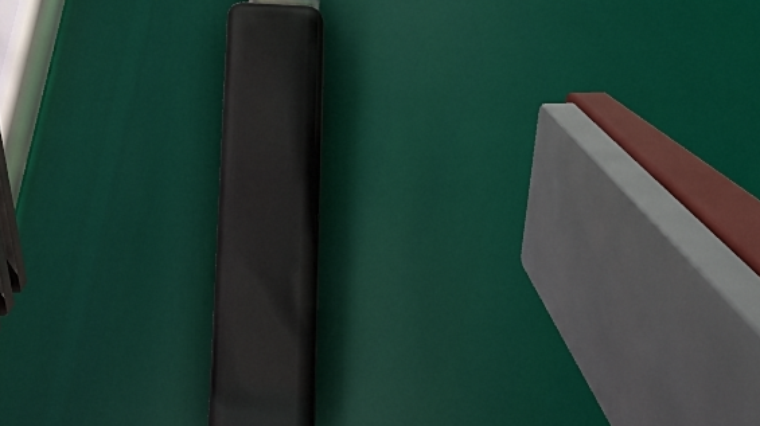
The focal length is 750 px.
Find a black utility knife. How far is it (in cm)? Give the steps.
Position in the image: (260, 179)
Edge pixels: (217, 204), (320, 207)
Apparent span = sqrt((320 - 217)^2 + (207 - 204)^2) = 103 px
Real span ≈ 2.3 cm
Depth = focal length * real span / apparent span = 750 * 2.3 / 103 = 16.7 cm
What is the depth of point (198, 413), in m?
0.17
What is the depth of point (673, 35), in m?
0.19
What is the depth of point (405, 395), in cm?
17.2
